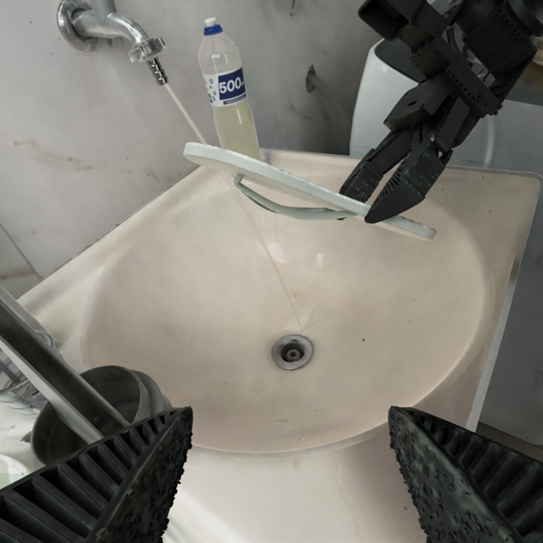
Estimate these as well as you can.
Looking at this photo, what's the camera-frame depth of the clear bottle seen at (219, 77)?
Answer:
Looks like 531 millimeters.
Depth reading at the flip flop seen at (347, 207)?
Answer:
Somewhere near 357 millimeters.
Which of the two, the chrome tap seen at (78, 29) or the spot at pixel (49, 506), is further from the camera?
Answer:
I'd go with the chrome tap seen at (78, 29).
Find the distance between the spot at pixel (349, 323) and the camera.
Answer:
It's roughly 574 millimeters from the lens.
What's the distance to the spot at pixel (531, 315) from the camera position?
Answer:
Approximately 805 millimeters.
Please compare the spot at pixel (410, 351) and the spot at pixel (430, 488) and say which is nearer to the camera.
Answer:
The spot at pixel (430, 488), by the look of it.
